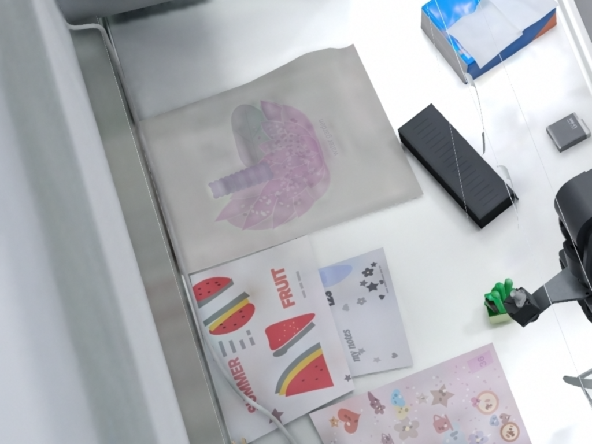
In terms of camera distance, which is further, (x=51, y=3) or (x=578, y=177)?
(x=51, y=3)

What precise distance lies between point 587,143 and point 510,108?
102 mm

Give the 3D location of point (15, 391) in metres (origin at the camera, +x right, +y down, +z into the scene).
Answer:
(-0.192, 0.116, 1.367)

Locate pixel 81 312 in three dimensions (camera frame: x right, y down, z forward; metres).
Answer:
(-0.193, 0.081, 1.790)

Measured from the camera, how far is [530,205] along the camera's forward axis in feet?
7.722

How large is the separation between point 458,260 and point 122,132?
1.439ft

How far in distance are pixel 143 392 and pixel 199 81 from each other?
0.571 m

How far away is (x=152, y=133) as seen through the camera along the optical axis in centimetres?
245.9

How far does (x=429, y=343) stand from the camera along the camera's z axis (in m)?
2.310

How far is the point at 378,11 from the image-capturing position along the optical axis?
8.131ft

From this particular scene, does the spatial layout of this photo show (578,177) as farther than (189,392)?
No

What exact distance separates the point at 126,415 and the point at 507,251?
0.649m

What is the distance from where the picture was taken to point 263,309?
2353mm

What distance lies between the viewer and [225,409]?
231.5 centimetres

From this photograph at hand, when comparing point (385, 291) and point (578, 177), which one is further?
point (385, 291)

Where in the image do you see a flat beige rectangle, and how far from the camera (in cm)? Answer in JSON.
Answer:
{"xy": [241, 142], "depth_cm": 243.7}

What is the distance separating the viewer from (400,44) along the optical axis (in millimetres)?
2457

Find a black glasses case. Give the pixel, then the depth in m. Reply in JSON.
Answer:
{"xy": [440, 154], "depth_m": 2.358}

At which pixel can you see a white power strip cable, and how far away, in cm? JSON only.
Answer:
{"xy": [222, 369], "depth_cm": 232.6}

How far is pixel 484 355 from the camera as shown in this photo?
2.293 m
